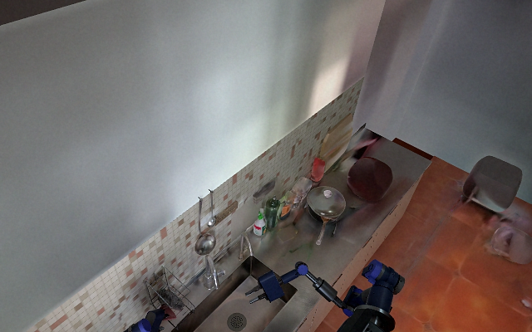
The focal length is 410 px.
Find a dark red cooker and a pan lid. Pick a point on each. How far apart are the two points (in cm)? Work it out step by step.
Dark red cooker: at (367, 183), depth: about 272.8 cm
Pan lid: at (319, 198), depth: about 261.7 cm
Offset in the image plane: about 35.2 cm
Depth offset = 272.8 - 261.7 = 11.1 cm
Straight-line distance = sqrt(offset in the image plane^2 + depth offset^2) = sqrt(35.2^2 + 11.1^2) = 36.9 cm
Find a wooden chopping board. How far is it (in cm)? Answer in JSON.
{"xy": [332, 153], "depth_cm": 294.6}
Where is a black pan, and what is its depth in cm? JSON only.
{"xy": [318, 217], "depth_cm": 261.1}
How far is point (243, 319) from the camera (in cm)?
235.9
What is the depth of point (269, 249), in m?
2.484
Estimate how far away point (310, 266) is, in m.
2.414
